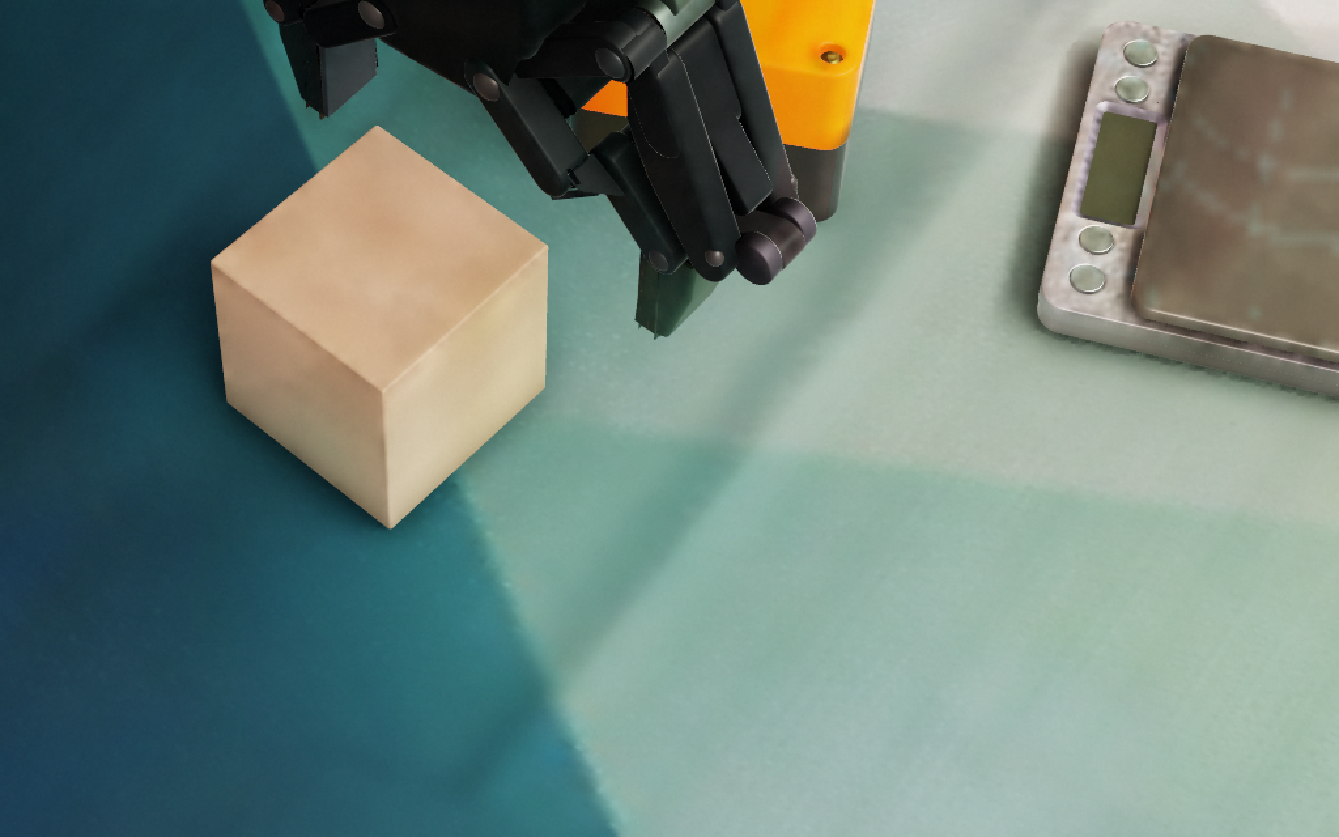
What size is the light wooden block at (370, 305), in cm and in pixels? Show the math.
True size ≈ 8.3 cm
Edge pixels: (278, 205), (491, 436)
Apparent size = √((491 − 278)² + (436 − 205)²) = 314 px
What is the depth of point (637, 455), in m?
0.86
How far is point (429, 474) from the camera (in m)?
0.84
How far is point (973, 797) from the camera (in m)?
0.81
